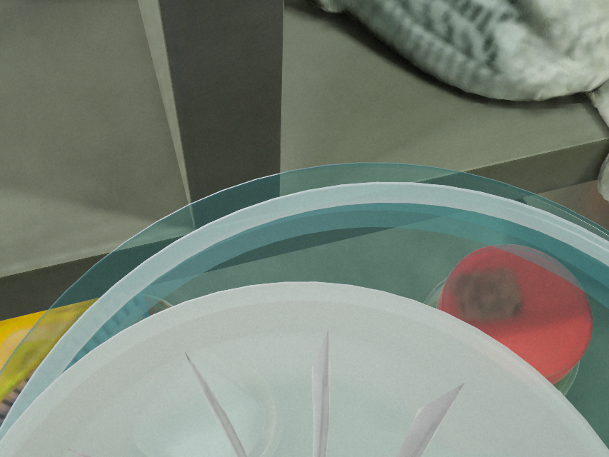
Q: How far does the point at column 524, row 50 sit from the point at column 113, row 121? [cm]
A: 8.4 centimeters
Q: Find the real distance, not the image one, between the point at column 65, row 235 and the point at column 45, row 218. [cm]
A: 0.6 centimeters
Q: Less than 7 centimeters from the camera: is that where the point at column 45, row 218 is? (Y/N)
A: N
